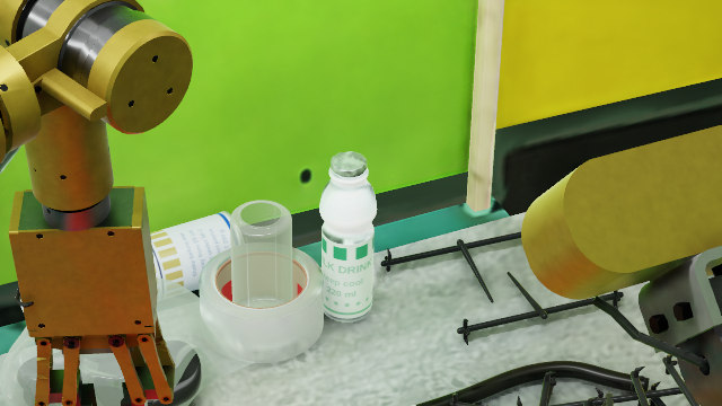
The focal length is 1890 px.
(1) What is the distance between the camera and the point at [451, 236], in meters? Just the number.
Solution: 1.74
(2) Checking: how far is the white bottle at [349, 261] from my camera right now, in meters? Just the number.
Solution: 1.59
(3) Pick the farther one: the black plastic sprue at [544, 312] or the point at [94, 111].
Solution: black plastic sprue at [544, 312]
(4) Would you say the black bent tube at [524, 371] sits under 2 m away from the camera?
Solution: Yes.
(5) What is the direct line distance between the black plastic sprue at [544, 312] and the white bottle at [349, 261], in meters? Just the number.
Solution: 0.18
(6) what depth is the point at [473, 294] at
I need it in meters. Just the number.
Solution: 1.67
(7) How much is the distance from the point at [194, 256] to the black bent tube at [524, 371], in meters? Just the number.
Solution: 0.31
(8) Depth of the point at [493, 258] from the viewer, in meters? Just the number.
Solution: 1.71
